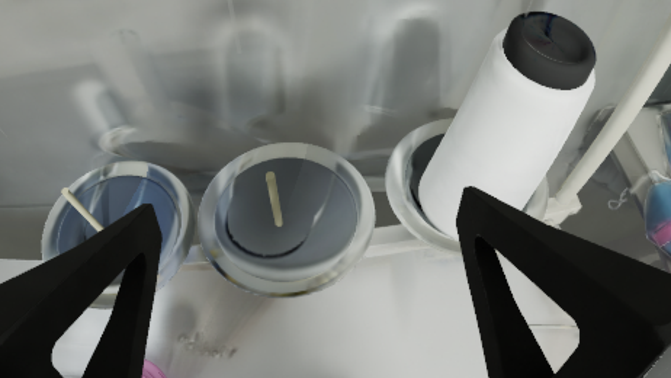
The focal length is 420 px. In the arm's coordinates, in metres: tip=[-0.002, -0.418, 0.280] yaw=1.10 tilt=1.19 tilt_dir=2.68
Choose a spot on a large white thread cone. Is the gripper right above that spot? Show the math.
Large white thread cone: at (532, 111)
Where the gripper would land: (313, 351)
Offset right in the picture: about 0.102 m
Offset up in the picture: about 0.057 m
Picture right, in the arm's axes = (cos(yaw), sin(yaw)) = (cos(1.10), sin(1.10)) = (0.454, 0.891)
Picture up, in the arm's axes = (-sin(yaw), cos(yaw)) = (-0.891, 0.454)
Move = offset right * picture right + offset up * picture up = 0.102 * (0.454, 0.891) + 0.057 * (-0.891, 0.454) = (-0.004, 0.117) m
New position = tip + move = (-0.002, -0.418) + (-0.004, 0.117) = (-0.006, -0.301) m
Distance to move = sqrt((-0.004)^2 + 0.117^2) = 0.117 m
Lined up (within 0.02 m)? 0.117 >= 0.02, so no
